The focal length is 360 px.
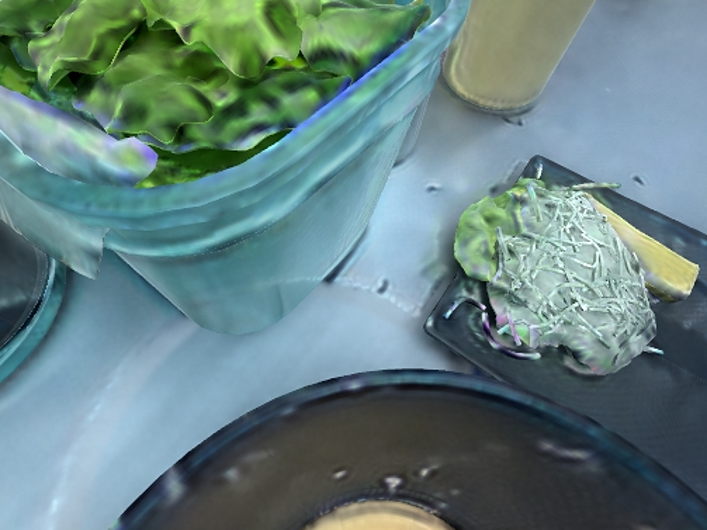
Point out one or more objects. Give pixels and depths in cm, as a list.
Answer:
- lettuce leaves (245,16): 9.0 cm

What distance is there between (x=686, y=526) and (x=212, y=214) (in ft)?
0.42

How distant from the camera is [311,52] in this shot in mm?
99

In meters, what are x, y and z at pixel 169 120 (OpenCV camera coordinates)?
(-0.045, -0.035, 0.085)

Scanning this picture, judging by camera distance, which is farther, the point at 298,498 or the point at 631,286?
the point at 631,286

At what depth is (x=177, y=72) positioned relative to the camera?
0.318 ft

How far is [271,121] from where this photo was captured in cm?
9.4

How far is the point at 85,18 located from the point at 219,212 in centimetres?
7.3

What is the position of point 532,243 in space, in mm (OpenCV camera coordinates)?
(83, -10, 174)

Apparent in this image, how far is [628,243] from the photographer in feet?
0.64

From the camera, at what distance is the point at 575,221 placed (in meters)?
0.18

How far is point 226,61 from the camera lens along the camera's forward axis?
0.09 meters

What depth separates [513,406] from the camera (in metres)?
0.10

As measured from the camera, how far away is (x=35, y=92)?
126mm

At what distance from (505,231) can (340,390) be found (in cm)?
13.5

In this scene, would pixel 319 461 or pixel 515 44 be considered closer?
pixel 319 461

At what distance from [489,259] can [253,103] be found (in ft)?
0.44

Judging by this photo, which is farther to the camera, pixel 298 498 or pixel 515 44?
pixel 515 44
